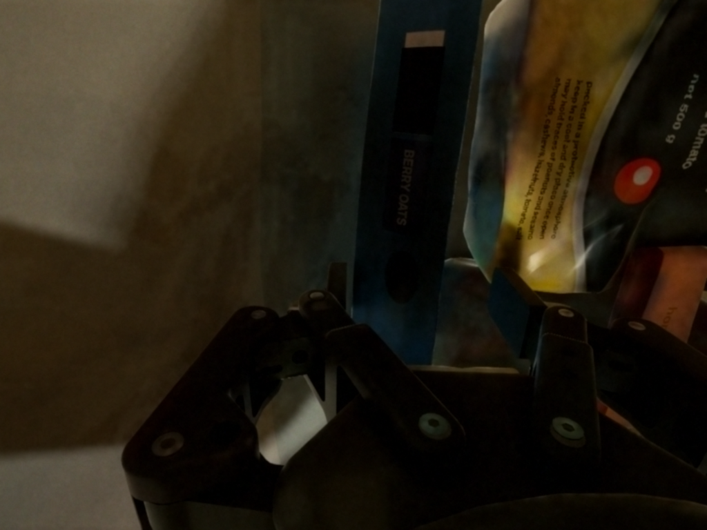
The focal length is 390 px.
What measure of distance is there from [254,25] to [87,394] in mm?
109

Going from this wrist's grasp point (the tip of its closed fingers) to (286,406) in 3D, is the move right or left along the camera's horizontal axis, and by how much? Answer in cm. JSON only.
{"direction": "left", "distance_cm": 6.3}

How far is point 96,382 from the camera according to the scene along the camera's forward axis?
92 mm

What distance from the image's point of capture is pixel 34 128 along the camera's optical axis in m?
0.069

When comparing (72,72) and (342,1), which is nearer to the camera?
(72,72)

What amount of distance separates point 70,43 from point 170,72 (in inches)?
0.92

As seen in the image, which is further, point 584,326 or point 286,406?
point 286,406

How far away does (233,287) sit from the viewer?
13.9 centimetres

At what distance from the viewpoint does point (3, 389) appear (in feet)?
0.240

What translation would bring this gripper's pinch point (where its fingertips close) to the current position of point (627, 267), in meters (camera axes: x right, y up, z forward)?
(0.096, 0.005, 0.002)

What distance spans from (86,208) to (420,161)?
3.70 inches

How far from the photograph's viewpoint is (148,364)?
0.106 metres

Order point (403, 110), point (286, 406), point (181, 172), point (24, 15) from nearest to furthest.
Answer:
point (24, 15), point (181, 172), point (403, 110), point (286, 406)

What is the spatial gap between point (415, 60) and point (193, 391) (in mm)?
111

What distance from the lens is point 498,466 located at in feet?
0.237

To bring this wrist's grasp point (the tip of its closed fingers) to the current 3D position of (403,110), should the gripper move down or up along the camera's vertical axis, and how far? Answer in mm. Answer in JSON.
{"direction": "up", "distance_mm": 57}

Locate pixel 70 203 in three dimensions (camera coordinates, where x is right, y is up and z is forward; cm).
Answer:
(-5.7, 1.2, 7.8)

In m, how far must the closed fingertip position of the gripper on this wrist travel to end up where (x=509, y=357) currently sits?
0.141

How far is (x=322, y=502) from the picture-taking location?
0.065 m

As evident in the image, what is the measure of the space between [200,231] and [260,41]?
61mm

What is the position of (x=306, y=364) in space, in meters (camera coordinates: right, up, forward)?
(-0.015, -0.031, 0.121)

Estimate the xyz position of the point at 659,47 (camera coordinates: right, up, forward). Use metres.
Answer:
(0.107, 0.076, 0.135)

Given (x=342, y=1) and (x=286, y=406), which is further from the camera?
(x=286, y=406)

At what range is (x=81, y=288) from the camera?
84 millimetres

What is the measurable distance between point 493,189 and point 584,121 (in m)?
0.043

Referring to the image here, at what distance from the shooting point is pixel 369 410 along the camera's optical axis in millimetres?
84

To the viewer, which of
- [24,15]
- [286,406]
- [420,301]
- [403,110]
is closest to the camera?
[24,15]
